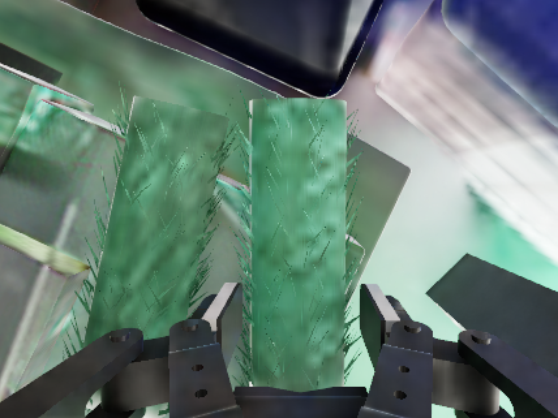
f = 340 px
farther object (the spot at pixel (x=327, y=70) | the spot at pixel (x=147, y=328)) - The spot at pixel (x=327, y=70).
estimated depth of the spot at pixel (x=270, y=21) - 23.4 inches.
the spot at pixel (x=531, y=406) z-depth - 2.9 inches.
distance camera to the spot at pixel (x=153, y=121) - 5.9 inches.
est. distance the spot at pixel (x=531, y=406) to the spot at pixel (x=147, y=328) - 5.6 inches.
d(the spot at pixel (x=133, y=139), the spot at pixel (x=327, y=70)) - 23.6 inches.
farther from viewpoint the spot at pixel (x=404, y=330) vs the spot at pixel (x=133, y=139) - The spot at pixel (x=133, y=139).
